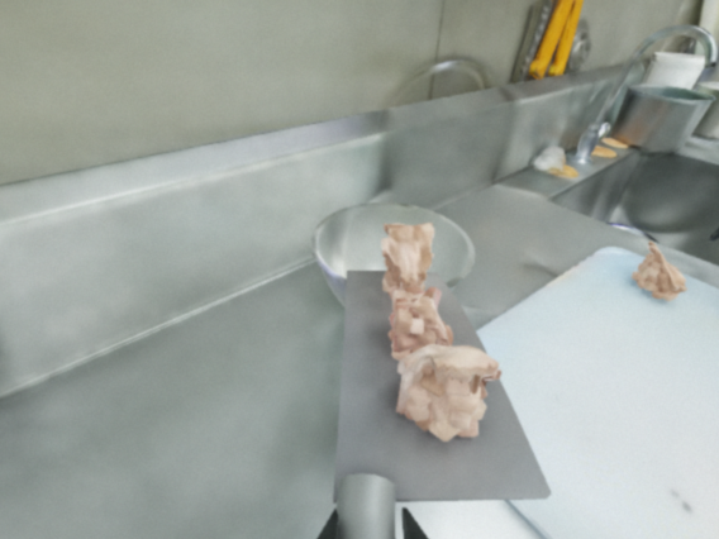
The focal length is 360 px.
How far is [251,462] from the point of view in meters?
0.27

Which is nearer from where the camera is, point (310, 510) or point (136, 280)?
point (310, 510)

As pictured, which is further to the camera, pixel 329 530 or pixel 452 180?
pixel 452 180

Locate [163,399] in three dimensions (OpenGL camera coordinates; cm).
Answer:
(-16.8, -11.1, -30.9)

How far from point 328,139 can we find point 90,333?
307 millimetres

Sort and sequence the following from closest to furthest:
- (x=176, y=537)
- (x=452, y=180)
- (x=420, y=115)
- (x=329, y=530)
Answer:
(x=329, y=530) → (x=176, y=537) → (x=420, y=115) → (x=452, y=180)

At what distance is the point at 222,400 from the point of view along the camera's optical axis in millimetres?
309

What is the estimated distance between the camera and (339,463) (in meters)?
0.15

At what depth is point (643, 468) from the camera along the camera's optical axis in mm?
262

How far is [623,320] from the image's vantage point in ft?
1.26

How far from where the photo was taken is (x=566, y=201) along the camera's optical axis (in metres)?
0.71

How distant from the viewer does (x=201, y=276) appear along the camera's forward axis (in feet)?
1.25

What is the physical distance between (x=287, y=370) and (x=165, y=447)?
0.362 ft

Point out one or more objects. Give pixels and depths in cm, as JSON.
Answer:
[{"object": "grey metal container", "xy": [663, 119], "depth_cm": 81.7}]

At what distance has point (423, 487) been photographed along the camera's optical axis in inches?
5.76

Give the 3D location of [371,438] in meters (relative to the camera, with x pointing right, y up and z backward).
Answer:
(0.006, -0.078, -0.166)

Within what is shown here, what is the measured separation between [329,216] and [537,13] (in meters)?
0.49

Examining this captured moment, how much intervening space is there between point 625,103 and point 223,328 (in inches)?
41.30
